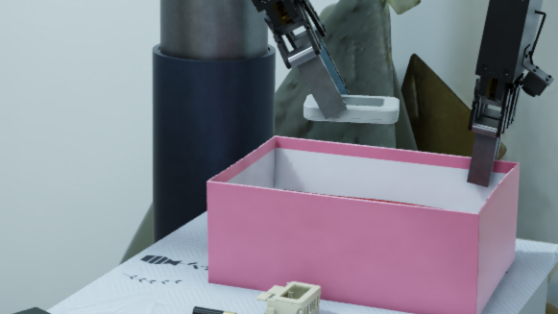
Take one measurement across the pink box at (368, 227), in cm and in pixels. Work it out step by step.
Physical size ≈ 32.5 cm
Endpoints: (207, 210), (515, 244)
Apparent size = sqrt((515 - 207)^2 + (244 - 210)^2) = 310 px
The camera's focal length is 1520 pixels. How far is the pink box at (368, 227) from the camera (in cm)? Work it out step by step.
Depth = focal length * physical size / apparent size = 1520 * 32.5 / 310 = 159.4 cm
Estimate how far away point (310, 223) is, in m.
1.507
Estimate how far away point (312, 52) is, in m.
1.427
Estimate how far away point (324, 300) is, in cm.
152.0
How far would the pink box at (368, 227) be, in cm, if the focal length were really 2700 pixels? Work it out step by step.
Depth = focal length * physical size / apparent size = 2700 * 32.5 / 310 = 283.1 cm
